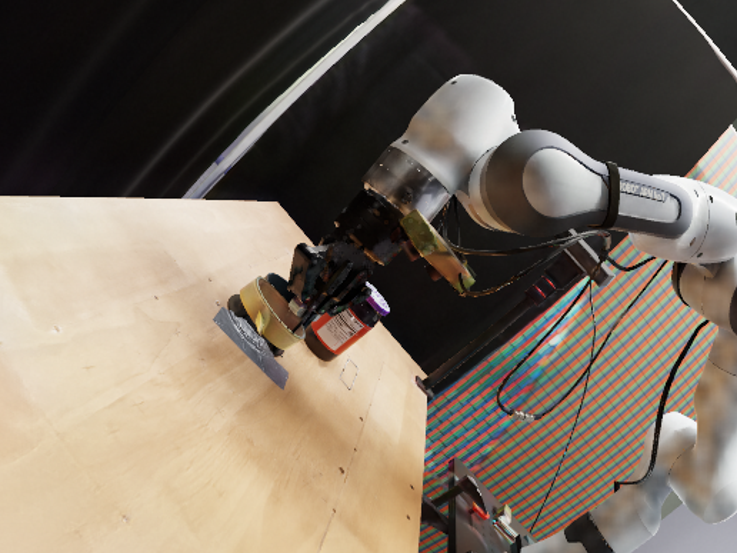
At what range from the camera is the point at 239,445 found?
0.442 meters

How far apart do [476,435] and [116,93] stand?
1356mm

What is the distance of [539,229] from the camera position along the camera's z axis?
16.44 inches

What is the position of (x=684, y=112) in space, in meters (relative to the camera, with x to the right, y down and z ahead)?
(0.879, -0.428, 1.079)

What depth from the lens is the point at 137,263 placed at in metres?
0.503

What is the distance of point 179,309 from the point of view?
0.518 meters

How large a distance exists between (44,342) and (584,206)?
476 millimetres

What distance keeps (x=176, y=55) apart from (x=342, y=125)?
0.522 m

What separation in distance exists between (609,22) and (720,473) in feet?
3.627

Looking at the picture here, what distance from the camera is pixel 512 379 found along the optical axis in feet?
4.674

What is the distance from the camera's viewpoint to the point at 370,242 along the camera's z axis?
0.488 meters

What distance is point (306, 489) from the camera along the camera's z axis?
477 mm

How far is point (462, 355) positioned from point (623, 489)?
18.84 inches

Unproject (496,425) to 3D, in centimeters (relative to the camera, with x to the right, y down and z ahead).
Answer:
(40.4, 47.4, 145.2)

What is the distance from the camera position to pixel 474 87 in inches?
18.61

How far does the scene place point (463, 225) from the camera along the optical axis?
1.197 metres

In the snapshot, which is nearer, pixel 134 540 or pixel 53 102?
pixel 134 540

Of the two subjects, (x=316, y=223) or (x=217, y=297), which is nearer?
(x=217, y=297)

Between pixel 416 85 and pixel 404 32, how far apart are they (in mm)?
172

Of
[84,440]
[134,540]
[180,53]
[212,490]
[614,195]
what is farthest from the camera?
[180,53]

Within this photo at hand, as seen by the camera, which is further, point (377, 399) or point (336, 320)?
point (377, 399)

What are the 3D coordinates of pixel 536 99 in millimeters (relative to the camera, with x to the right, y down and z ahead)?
(434, -444, 1125)

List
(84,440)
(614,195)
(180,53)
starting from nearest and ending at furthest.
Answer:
(84,440) → (614,195) → (180,53)
